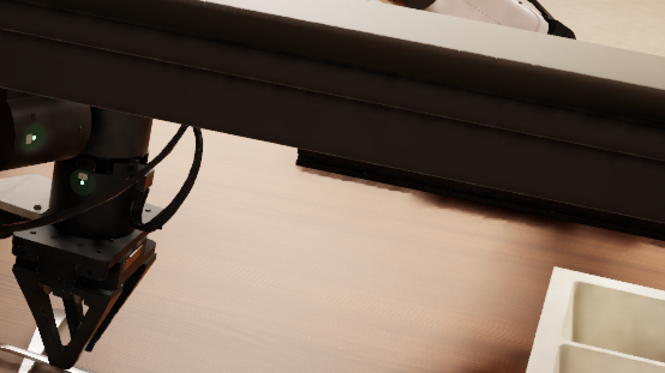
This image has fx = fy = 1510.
(1) Estimate depth: the spot at (x=246, y=320). Give it in meters. Return JSON.
Solution: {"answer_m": 1.127}
(2) Quick one: depth of the spot at (x=598, y=142)? Give it in meters. Return JSON.
Solution: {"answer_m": 0.469}
(3) Is the spot at (x=604, y=70) set back farther from the camera than the spot at (x=455, y=268)? Return JSON.
Solution: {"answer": false}
(4) Of the spot at (x=180, y=311) and the spot at (x=154, y=32), which is a longer way from the camera? Return JSON.
Solution: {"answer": "spot at (x=180, y=311)"}
(5) In this image, is the spot at (x=159, y=318) over 2 m away from the camera? Return JSON.
Solution: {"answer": false}
